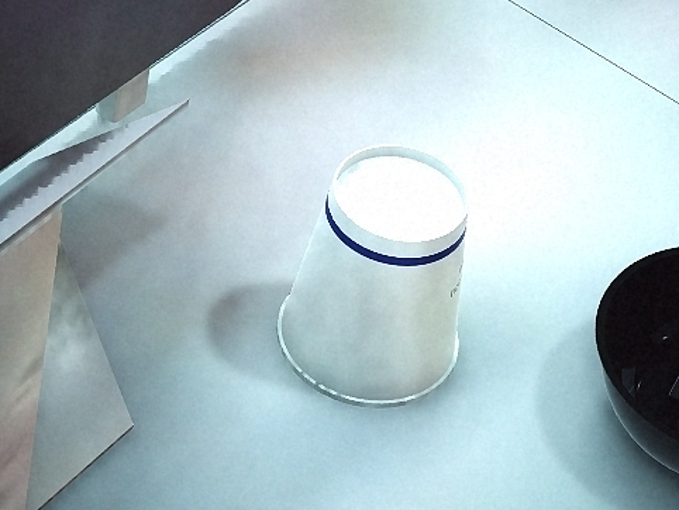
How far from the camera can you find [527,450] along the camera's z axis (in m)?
1.01

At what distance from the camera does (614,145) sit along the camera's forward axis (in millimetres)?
1145

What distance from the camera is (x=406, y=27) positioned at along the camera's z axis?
1.18 m

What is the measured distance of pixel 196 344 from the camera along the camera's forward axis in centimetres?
102.1

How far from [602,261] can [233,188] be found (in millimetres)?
167

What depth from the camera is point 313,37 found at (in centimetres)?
116.7

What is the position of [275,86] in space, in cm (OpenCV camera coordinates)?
(-3.0, -7.8, 113.9)

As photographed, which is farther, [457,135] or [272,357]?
[457,135]

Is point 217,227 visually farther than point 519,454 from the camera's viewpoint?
Yes

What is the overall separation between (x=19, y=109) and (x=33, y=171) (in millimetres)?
30

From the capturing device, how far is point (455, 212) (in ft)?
3.22

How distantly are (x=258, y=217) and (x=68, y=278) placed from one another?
0.309ft

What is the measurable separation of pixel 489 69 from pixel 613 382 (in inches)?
9.28

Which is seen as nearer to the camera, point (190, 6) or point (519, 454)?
point (519, 454)

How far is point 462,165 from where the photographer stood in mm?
1121

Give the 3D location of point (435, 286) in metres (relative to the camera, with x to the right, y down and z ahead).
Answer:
(0.038, 0.013, 0.980)

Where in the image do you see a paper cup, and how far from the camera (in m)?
(407, 258), 0.963 m

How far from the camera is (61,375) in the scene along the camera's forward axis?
3.265ft
